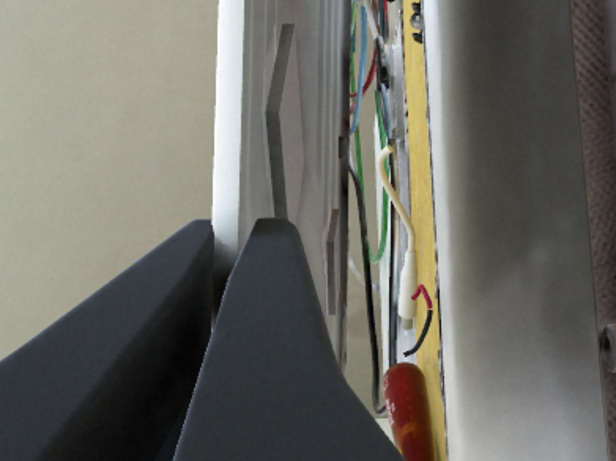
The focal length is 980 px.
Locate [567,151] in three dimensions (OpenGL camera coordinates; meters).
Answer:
(0.037, 0.011, -0.135)

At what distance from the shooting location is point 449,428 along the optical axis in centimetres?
29.7

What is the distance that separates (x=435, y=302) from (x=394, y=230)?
113 mm

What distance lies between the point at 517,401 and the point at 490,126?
5.7 cm

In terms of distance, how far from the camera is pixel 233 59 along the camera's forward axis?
0.274ft

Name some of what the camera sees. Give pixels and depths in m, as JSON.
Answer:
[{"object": "black cable", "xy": [364, 243], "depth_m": 0.641}]

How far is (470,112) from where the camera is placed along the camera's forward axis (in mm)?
229

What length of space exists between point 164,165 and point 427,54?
553 millimetres

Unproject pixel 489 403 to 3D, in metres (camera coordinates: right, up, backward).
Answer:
(0.041, -0.039, -0.216)

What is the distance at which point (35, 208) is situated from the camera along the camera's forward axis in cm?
85.3

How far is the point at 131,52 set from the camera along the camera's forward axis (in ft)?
2.82

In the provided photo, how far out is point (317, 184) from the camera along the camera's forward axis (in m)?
0.22

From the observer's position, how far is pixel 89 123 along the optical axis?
0.86 m

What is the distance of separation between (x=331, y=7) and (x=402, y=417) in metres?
0.20

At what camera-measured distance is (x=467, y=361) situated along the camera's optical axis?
0.25m
